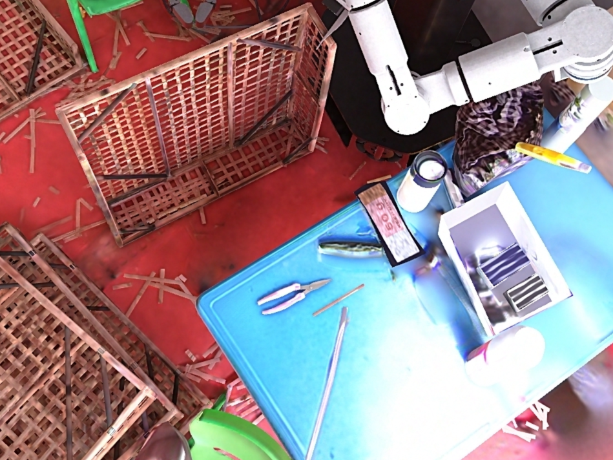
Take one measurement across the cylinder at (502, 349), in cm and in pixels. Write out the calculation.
Actual span ~ 8.4 cm
Edge pixels: (496, 335), (513, 375)
Span in pixels = sqrt((513 - 496)**2 + (375 - 335)**2) = 43 px
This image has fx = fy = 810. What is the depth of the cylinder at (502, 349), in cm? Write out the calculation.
Depth = focal length * actual span / span in pixels = 810 * 8.4 / 43 = 158.2 cm
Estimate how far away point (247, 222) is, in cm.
238.7
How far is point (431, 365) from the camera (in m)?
1.802
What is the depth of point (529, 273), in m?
1.905
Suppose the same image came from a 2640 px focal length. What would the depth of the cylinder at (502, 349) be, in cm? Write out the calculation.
Depth = focal length * actual span / span in pixels = 2640 * 8.4 / 43 = 515.7 cm
